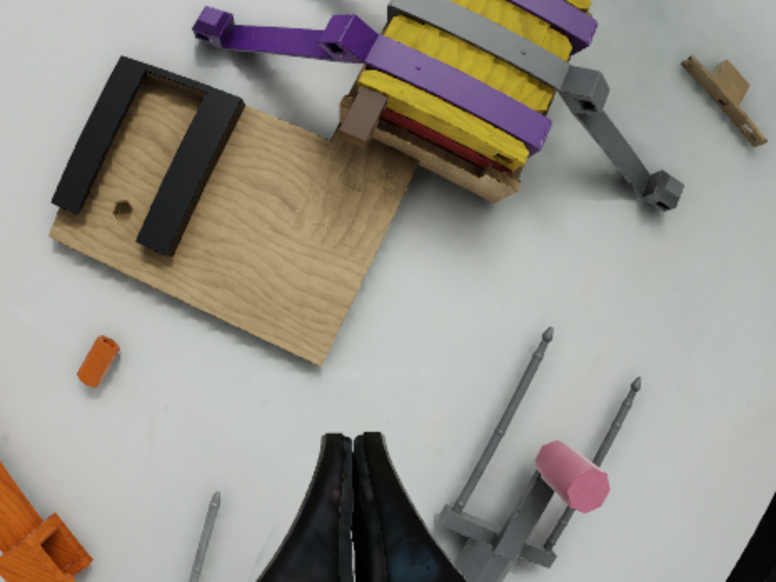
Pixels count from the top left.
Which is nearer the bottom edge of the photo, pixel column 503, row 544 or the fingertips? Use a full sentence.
Pixel column 503, row 544 is nearer the bottom of the photo than the fingertips.

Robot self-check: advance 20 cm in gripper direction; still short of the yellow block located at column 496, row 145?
No.

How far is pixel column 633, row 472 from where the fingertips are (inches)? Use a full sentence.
The straight-line distance between the gripper tips and pixel column 633, row 472 is 8 in.

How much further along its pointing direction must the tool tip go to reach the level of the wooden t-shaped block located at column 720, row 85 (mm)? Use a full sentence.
Ignoring sideways offset, the wooden t-shaped block located at column 720, row 85 is ahead of the fingertips along the tool axis by 163 mm.

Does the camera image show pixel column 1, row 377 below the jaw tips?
No.

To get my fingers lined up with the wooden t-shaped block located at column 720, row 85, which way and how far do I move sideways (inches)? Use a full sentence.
The off-center distance of the wooden t-shaped block located at column 720, row 85 from the gripper centerline is 8 in to the right.

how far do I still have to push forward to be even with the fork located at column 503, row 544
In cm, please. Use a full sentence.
For the fingertips to be even with the fork located at column 503, row 544, the arm must advance 5 cm.

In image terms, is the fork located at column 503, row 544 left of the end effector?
No.

